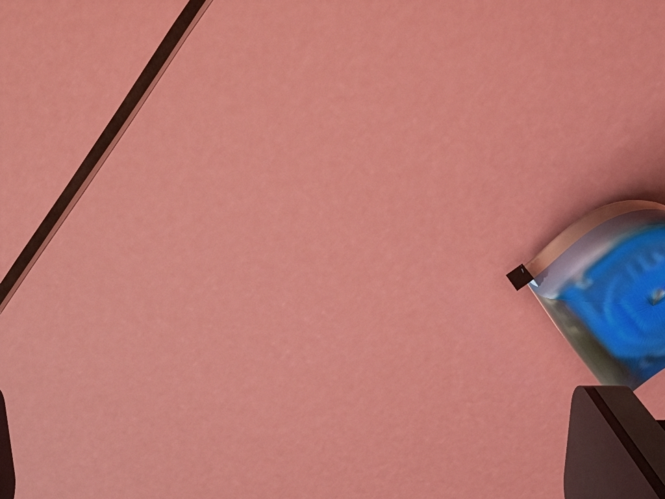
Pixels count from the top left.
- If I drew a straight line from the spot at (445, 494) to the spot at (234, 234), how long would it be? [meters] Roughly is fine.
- ~0.14 m
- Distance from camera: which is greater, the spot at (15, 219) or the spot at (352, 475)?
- The spot at (352, 475)
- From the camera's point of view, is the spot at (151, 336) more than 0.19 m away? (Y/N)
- Y
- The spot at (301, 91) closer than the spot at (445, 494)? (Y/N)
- Y
